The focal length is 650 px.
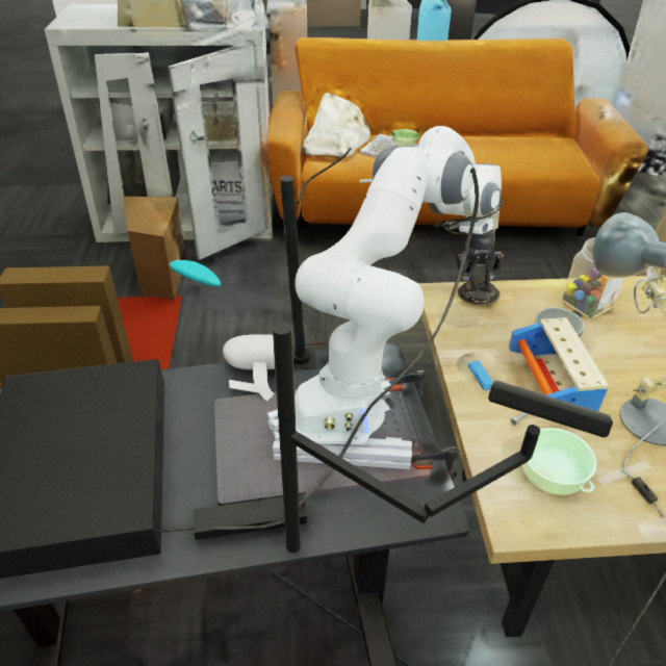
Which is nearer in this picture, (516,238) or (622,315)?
(622,315)

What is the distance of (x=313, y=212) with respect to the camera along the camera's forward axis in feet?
11.32

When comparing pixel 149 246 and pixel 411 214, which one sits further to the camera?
pixel 149 246

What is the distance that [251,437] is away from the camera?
4.842ft

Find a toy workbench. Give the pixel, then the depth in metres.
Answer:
[553, 332], 1.610 metres

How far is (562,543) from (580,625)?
837mm

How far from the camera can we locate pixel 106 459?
1.33 metres

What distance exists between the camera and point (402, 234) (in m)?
1.23

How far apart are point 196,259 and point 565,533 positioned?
100.24 inches

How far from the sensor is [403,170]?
124.4 cm

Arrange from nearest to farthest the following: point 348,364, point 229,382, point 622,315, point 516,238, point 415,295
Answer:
point 415,295 → point 348,364 → point 229,382 → point 622,315 → point 516,238

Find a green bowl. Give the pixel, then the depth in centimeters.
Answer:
[562, 459], 145.2 centimeters

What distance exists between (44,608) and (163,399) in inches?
27.96

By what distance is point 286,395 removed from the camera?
0.98m

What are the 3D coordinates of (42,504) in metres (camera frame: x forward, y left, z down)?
(1.252, 0.563, 0.332)

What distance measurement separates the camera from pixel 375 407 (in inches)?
54.52

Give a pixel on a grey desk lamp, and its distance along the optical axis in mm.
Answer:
(642,250), 1438 mm

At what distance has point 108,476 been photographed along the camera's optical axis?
51.26 inches

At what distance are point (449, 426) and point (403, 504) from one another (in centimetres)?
163.7

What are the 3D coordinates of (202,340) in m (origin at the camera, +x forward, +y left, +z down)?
(2.915, 0.589, 0.035)
